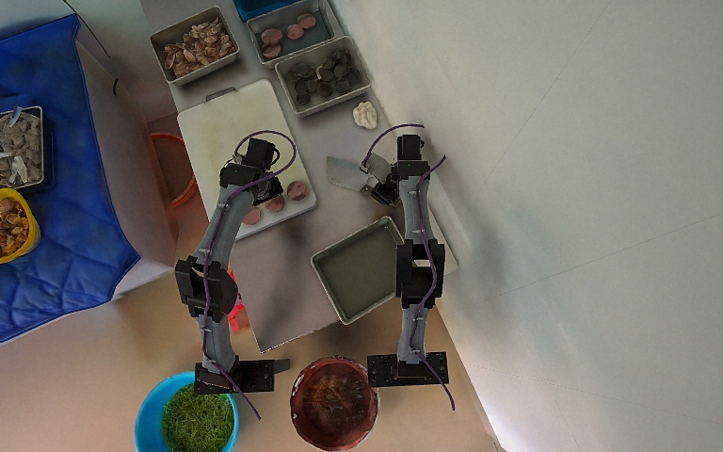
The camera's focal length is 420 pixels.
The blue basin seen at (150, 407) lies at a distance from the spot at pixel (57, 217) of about 0.82 meters.
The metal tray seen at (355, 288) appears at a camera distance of 1.17 meters.
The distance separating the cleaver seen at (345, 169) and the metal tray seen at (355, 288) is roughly 0.36 meters.
